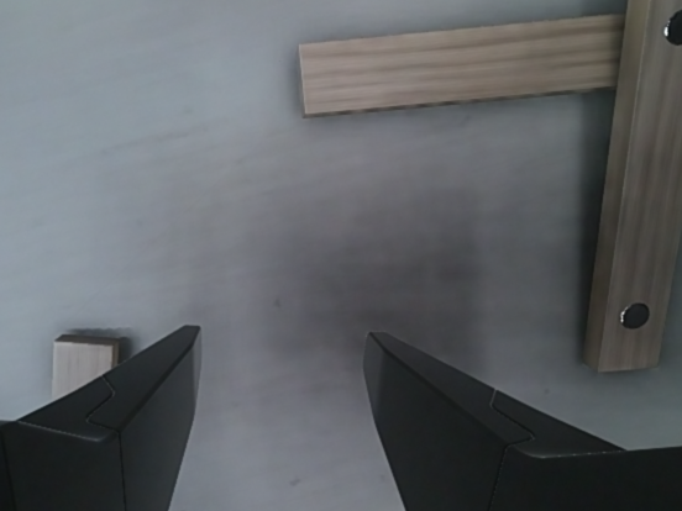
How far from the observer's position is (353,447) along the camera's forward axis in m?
0.147

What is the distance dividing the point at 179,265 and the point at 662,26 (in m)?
0.135

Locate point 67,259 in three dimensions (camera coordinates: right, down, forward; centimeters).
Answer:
(-8.1, 0.1, 12.0)

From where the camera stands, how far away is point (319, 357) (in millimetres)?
141

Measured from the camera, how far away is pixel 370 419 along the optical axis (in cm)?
14.7

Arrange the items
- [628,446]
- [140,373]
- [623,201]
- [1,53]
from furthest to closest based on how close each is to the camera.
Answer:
[628,446] > [623,201] > [1,53] > [140,373]

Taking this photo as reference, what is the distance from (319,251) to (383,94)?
0.046 metres

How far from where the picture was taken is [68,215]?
0.119 metres

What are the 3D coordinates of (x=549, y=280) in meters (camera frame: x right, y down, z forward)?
(0.058, 0.008, 0.152)

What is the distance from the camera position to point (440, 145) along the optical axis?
0.456 ft

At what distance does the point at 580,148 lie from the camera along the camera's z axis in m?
0.148

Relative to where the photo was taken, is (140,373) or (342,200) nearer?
(140,373)

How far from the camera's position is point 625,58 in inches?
5.32

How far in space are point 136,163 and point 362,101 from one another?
65 mm

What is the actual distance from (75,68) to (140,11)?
0.024 meters

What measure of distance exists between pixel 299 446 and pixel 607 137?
0.418 ft

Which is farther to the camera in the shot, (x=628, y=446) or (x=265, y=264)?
(x=628, y=446)

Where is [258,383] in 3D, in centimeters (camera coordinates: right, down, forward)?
(-2.7, 4.0, 13.8)

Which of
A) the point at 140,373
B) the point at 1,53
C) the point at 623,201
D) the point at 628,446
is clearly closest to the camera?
the point at 140,373

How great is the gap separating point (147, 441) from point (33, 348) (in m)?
0.087

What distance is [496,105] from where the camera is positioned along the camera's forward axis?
14.1cm

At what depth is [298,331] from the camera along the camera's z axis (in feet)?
0.453
